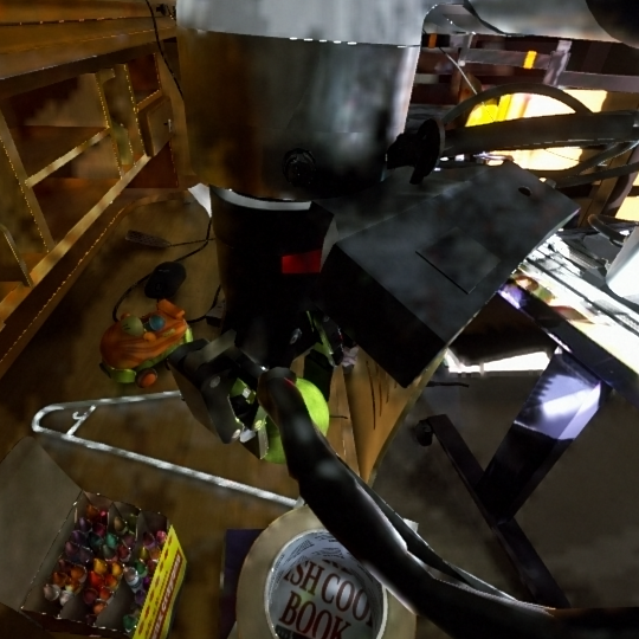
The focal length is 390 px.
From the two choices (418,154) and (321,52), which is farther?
(418,154)

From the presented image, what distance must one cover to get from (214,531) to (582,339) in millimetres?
671

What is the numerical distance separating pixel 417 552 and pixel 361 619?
10.84 inches

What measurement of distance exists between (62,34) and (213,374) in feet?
1.503

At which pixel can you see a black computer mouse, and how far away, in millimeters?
(163, 275), 678 millimeters

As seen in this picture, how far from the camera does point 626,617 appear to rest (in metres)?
0.065

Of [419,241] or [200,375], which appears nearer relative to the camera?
[419,241]

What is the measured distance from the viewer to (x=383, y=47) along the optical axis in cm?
11.8

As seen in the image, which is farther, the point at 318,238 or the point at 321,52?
the point at 318,238

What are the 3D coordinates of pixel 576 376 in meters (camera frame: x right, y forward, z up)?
(0.469, 0.731, -0.105)

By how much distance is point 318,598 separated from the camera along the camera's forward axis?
294mm

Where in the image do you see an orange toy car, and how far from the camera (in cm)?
[120,343], 49.0 cm

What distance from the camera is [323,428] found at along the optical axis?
0.866 feet

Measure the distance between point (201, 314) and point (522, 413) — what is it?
2.349 feet

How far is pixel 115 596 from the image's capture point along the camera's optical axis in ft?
0.828

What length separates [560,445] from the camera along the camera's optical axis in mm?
807

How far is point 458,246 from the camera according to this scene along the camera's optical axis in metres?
0.117

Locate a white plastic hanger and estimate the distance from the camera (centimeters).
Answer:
[34, 424], 44.7 centimeters

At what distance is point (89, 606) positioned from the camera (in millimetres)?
248

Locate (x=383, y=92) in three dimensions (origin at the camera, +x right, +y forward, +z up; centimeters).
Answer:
(2.1, 12.7, 7.3)
